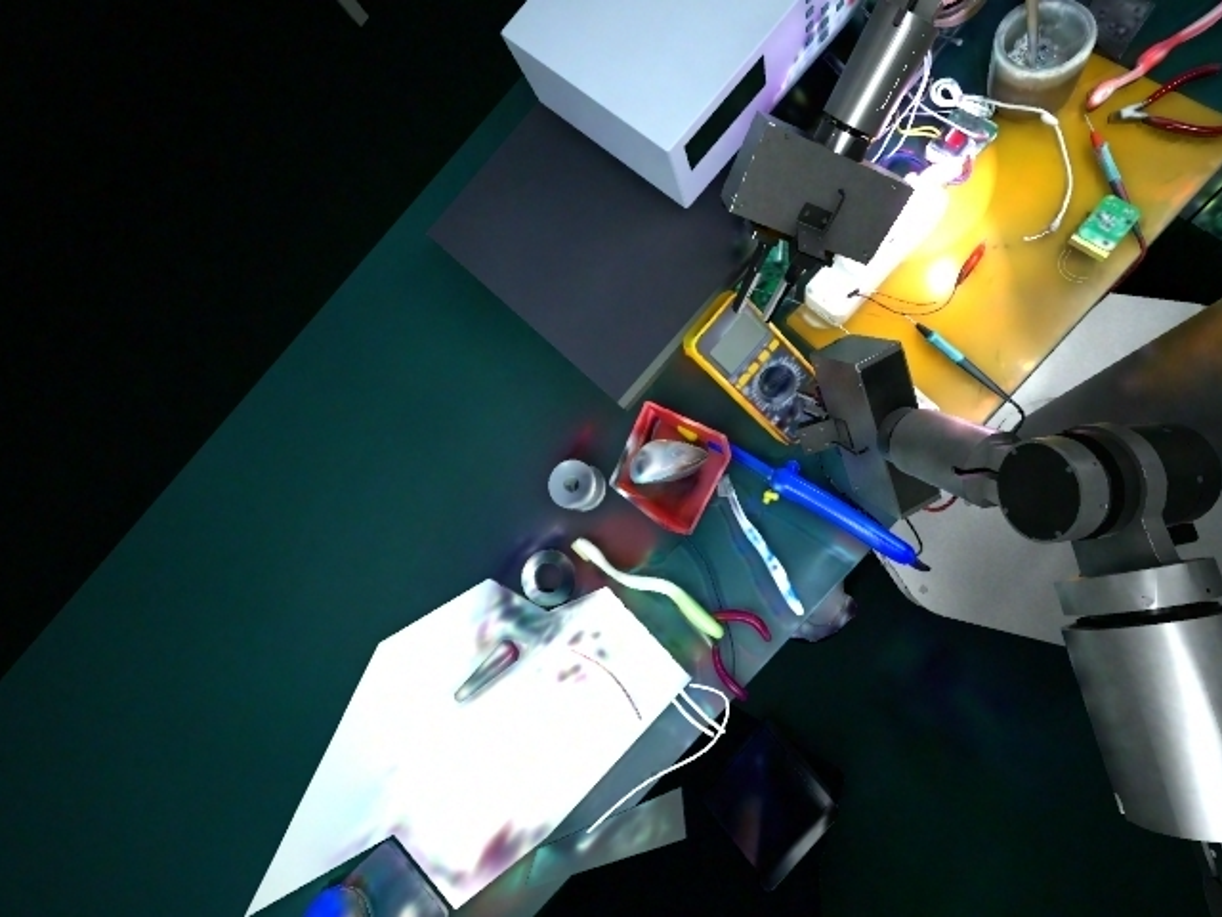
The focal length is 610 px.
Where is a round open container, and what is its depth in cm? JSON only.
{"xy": [1058, 35], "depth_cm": 71.1}
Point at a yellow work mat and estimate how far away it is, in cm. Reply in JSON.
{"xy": [1026, 297], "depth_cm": 70.6}
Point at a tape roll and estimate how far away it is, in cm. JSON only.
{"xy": [562, 564], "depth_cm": 76.6}
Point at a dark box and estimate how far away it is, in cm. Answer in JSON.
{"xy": [758, 782], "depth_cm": 125.6}
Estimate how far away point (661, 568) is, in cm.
75.2
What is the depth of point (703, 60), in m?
0.605
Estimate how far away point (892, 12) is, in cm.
44.2
